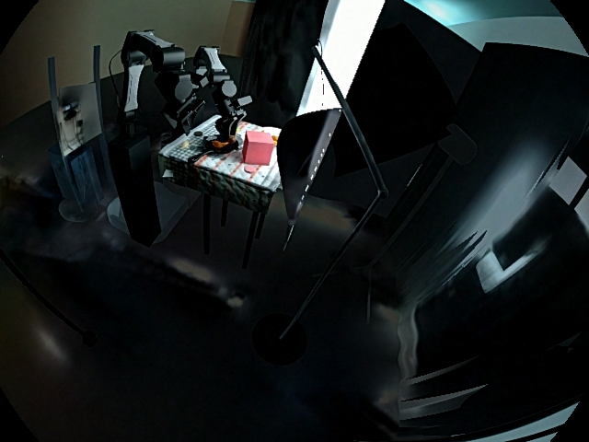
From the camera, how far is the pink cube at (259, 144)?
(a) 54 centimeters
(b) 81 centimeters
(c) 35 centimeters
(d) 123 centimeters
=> (b)
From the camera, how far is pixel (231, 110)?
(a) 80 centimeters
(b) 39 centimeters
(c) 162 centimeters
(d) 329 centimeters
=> (a)
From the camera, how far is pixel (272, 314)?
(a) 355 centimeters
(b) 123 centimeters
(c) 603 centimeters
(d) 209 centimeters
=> (b)
